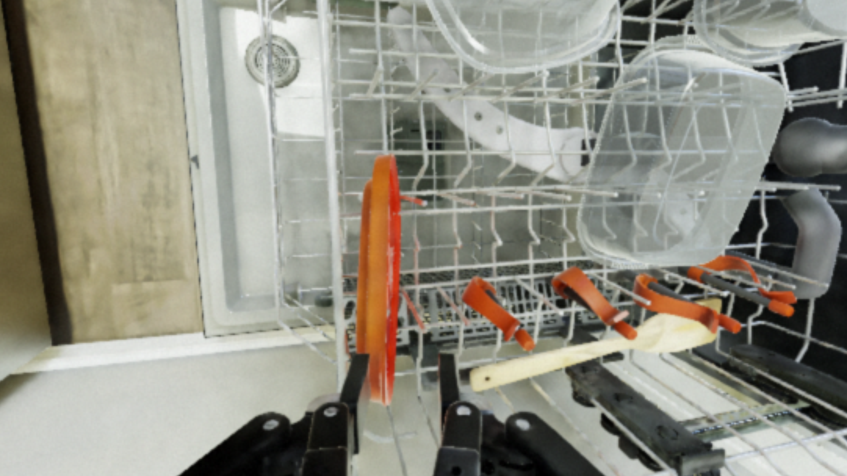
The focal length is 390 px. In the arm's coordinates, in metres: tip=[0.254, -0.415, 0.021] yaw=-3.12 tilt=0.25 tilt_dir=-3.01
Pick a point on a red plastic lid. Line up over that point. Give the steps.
Red plastic lid: pixel (385, 198)
Where the gripper would land: (372, 293)
Gap right in the picture ~ 0.002 m
Gap up in the picture ~ 0.074 m
Picture right, in the arm's axes = (cos(yaw), sin(yaw)) = (cos(-3.12), sin(-3.12)) = (-1.000, -0.022)
Picture up, in the arm's axes = (-sin(yaw), cos(yaw)) = (0.022, -1.000)
Move = gap right * picture right + gap up * picture up = 0.002 * (-1.000, -0.022) + 0.074 * (0.022, -1.000) = (0.000, -0.074) m
Target = tip + move = (0.254, -0.415) + (0.000, -0.074) = (0.254, -0.489) m
Distance to move = sqrt(0.000**2 + (-0.074)**2) = 0.074 m
Already lined up (within 0.02 m)? 0.074 >= 0.02, so no
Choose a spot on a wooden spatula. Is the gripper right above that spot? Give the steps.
Wooden spatula: pixel (669, 334)
Where the gripper would land: (372, 293)
Gap right in the picture ~ 0.339 m
Gap up in the picture ~ -0.098 m
Picture right, in the arm's axes = (cos(yaw), sin(yaw)) = (cos(-3.12), sin(-3.12)) = (-1.000, -0.022)
Picture up, in the arm's axes = (-sin(yaw), cos(yaw)) = (0.022, -1.000)
Move = gap right * picture right + gap up * picture up = 0.339 * (-1.000, -0.022) + (-0.098) * (0.022, -1.000) = (-0.341, 0.091) m
Target = tip + move = (0.254, -0.415) + (-0.341, 0.091) = (-0.087, -0.324) m
Distance to move = sqrt((-0.341)**2 + 0.091**2) = 0.353 m
Lined up (within 0.02 m)? 0.353 >= 0.02, so no
